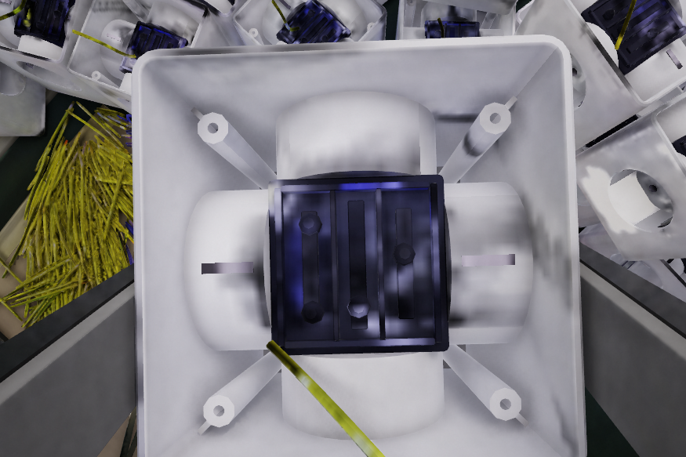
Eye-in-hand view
Input: The piled yellow wires seen at [68, 219] closer than 7 inches to the fingertips? Return a boolean.
Output: false
